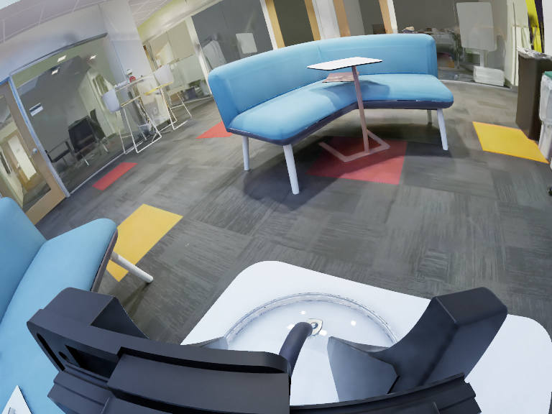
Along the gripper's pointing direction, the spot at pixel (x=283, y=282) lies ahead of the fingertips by 114 mm.
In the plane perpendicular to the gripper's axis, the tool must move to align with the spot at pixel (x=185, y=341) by 96 mm left and 79 mm down.
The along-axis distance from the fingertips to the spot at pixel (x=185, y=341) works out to 58 mm.
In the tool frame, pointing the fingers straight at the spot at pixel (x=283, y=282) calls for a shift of 6 mm right and 35 mm down.
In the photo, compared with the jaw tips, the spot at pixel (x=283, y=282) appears higher.
